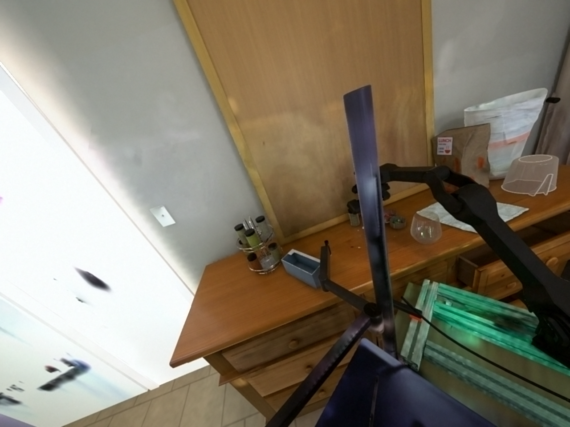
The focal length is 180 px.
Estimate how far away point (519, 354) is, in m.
0.418
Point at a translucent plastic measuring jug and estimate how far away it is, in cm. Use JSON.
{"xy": [534, 172], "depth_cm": 66.2}
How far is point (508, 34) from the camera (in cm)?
86.0
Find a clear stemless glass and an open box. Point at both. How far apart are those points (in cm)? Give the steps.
Clear stemless glass: at (431, 228), depth ≈ 60.1 cm
Open box: at (291, 261), depth ≈ 77.5 cm
Gap across the image ≈ 49.7 cm
Depth gap = 77.5 - 60.1 = 17.4 cm
Total distance = √(gap across the image² + depth gap²) = √(49.7² + 17.4²) = 52.7 cm
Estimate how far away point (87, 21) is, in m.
0.611
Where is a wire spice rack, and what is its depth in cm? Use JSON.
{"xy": [270, 263], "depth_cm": 84.8}
